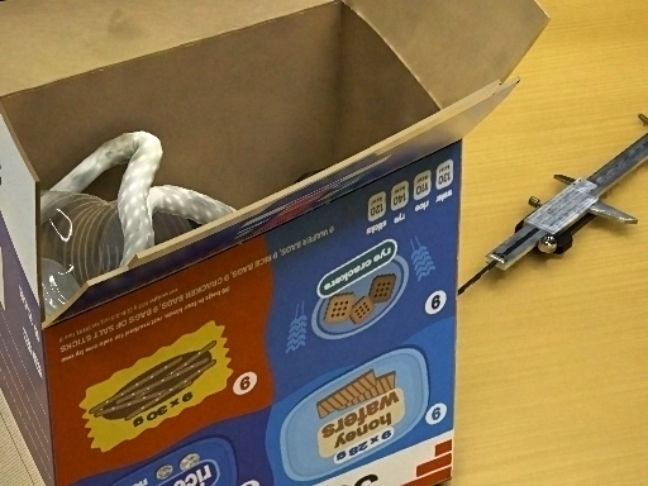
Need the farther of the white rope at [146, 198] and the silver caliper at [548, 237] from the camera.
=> the silver caliper
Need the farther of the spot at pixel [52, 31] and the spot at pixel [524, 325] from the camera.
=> the spot at pixel [524, 325]
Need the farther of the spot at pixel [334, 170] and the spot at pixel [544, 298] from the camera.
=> the spot at pixel [544, 298]
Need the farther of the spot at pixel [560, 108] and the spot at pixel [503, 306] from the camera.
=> the spot at pixel [560, 108]
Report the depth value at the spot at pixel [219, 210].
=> ~930 millimeters
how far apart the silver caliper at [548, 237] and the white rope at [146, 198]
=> ~362 millimeters
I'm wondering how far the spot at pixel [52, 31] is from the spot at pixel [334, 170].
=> ~268 millimeters
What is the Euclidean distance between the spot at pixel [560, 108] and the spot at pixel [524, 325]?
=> ~254 millimeters
